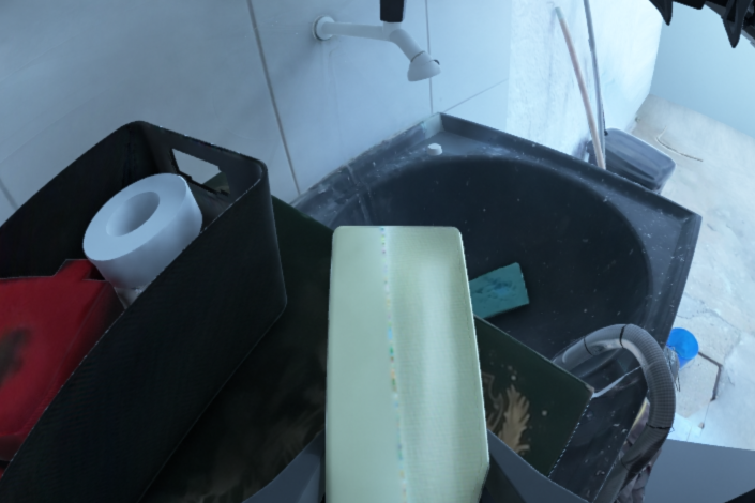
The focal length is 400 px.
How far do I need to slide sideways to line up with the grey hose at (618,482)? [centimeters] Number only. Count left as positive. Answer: -21.7
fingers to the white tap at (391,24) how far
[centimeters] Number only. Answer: 43.6
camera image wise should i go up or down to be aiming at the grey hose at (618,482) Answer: down
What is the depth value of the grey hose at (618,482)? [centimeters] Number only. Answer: 32.9
